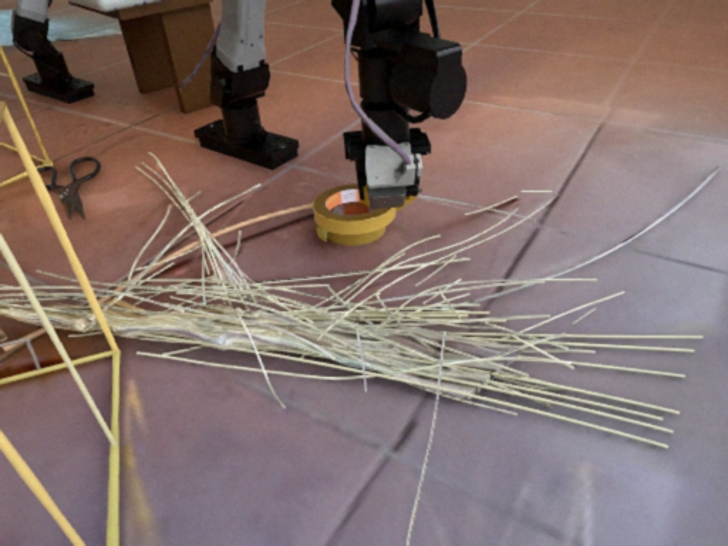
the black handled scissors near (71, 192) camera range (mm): 847
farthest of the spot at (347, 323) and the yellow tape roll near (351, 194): yellow tape roll near (351, 194)
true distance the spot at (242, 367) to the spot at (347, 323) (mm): 114
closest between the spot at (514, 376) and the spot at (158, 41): spot at (514, 376)
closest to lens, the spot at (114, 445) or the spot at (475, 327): spot at (114, 445)
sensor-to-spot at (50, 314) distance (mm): 578
